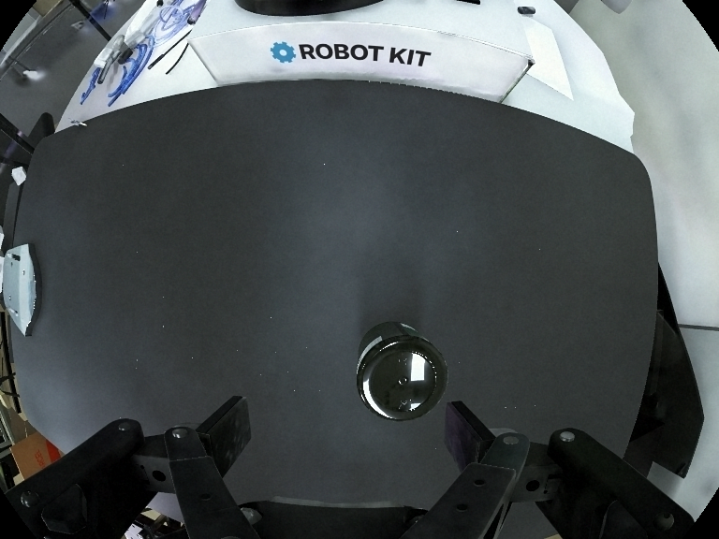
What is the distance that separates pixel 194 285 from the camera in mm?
304

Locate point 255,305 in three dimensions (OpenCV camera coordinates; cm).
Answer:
(-11.4, 4.0, 30.2)

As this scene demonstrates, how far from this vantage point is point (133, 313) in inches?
11.92

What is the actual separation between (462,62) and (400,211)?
0.206m

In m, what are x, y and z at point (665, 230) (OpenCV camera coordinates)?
(1.322, -0.168, 0.741)

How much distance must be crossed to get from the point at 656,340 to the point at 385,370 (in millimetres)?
1302

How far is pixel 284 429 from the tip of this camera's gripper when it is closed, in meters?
0.223

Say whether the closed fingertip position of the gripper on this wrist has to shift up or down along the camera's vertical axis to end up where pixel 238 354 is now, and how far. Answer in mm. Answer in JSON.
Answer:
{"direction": "down", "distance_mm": 28}

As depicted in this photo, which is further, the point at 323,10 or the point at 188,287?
the point at 188,287

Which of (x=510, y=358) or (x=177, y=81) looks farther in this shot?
(x=177, y=81)

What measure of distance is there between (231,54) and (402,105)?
23.3 cm

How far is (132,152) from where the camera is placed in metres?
0.316

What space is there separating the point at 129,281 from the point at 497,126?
526 mm

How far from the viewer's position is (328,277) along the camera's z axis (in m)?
0.303

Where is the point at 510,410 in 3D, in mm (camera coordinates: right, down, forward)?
(185, 172, 292)

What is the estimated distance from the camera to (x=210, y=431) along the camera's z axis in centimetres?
7.6

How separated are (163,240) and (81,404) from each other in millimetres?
355

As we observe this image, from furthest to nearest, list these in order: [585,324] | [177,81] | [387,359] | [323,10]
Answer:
[177,81] → [585,324] → [323,10] → [387,359]

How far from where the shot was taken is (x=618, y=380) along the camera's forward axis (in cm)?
29.0

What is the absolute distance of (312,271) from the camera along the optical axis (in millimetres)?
304

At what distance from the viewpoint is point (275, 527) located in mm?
40

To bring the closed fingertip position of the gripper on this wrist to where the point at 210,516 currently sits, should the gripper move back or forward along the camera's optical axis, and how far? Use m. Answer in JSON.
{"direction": "back", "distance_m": 0.091}

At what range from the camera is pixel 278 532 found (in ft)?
0.125

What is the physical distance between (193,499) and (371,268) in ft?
0.900

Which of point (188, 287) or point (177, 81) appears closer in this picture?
point (188, 287)

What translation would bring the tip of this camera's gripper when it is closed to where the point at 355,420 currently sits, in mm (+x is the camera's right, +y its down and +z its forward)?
(1, 101, 170)

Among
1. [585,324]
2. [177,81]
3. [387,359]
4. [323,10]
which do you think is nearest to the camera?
[387,359]
